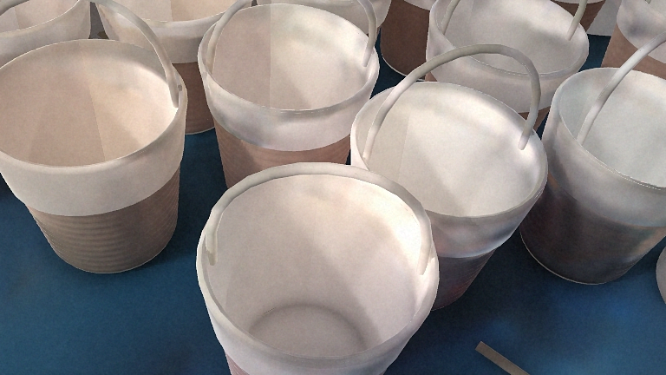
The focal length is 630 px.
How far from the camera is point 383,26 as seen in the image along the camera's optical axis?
1.235ft

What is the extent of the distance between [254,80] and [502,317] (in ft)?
0.518

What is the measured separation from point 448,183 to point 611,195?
0.238 feet

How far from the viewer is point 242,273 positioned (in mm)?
231

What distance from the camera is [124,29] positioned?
27.6 centimetres

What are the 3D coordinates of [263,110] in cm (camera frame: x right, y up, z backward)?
(-2.6, 2.9, -23.5)

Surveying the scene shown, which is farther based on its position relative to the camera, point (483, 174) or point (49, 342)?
point (483, 174)

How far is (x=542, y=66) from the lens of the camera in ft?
1.065

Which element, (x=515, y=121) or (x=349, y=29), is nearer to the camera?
(x=515, y=121)

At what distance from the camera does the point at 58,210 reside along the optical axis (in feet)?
0.746

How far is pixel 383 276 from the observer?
23.2 centimetres

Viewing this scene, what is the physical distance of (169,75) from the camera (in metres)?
0.234

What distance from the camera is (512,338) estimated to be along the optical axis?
0.887ft

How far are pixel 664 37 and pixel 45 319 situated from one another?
0.258 m

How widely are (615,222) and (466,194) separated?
64mm

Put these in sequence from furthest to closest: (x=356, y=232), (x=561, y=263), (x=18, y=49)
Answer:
(x=561, y=263) → (x=18, y=49) → (x=356, y=232)

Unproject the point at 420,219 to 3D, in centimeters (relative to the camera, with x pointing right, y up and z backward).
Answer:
(2.5, -0.9, -18.2)

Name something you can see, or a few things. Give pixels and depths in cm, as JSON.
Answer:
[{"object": "flat brown strip", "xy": [486, 350], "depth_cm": 26.3}, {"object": "small bucket", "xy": [297, 270], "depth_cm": 25.1}]
